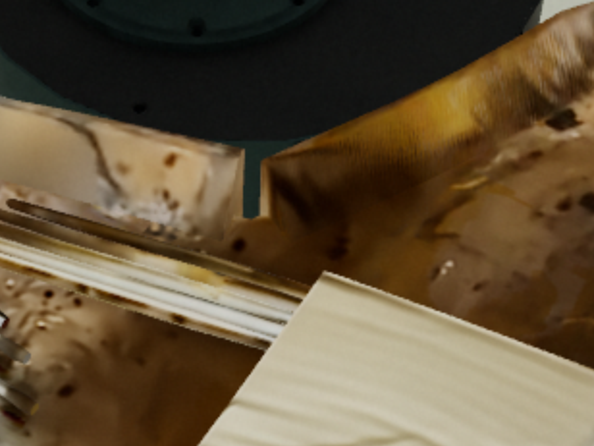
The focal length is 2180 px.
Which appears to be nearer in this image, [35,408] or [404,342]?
[404,342]

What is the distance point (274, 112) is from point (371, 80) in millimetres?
83

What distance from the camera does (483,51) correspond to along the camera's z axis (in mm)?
1703

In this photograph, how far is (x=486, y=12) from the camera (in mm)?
1730

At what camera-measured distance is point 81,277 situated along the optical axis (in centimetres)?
84.5

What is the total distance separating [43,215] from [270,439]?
0.907ft

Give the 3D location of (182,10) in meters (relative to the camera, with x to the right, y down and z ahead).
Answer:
(-0.088, -0.163, 1.684)

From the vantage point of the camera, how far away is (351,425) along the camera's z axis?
0.607 metres

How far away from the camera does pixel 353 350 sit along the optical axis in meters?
0.627

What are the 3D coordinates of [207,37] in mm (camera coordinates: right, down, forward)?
(-69, -143, 1686)

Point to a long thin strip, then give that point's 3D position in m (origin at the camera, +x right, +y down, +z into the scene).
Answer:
(151, 244), at (-0.057, 0.008, 0.853)

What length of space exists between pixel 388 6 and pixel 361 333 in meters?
1.117

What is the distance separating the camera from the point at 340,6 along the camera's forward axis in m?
1.728

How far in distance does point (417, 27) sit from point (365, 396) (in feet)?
3.687

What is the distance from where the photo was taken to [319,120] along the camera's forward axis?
1.649 metres

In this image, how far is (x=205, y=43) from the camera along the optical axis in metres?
1.682
